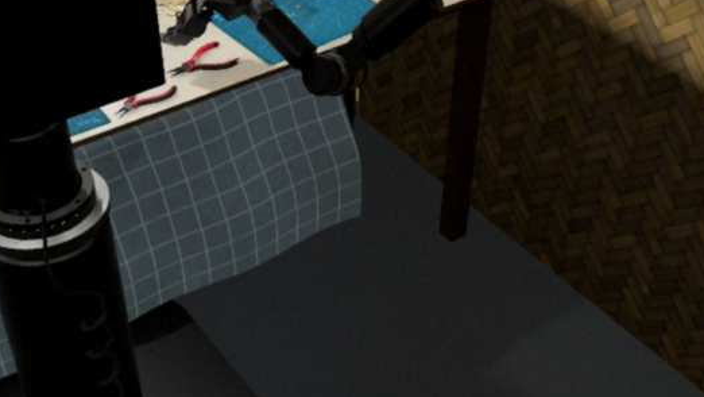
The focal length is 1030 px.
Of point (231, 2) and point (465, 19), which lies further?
point (465, 19)

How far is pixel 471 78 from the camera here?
230.7 cm

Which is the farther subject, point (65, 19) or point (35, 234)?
point (35, 234)

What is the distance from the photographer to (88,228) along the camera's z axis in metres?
1.192

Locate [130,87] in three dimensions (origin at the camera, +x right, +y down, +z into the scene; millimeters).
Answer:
(-240, -120, 1110)

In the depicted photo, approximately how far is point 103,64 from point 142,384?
811mm

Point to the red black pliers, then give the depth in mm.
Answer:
[215, 66], 1847 mm

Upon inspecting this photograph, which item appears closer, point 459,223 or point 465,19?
point 465,19

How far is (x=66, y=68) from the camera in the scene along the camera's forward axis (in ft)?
3.443

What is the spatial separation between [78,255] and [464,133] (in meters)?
1.347

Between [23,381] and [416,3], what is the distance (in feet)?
2.500

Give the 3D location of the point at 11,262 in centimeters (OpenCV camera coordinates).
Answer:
(-39.6, 7.4, 119.0)

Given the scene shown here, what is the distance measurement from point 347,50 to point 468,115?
2.676 feet

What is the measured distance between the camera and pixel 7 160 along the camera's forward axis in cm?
112.4

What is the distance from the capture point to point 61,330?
49.55 inches

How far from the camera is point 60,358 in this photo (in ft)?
4.229

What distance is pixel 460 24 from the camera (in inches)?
88.64

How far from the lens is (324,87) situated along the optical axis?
1.591 meters
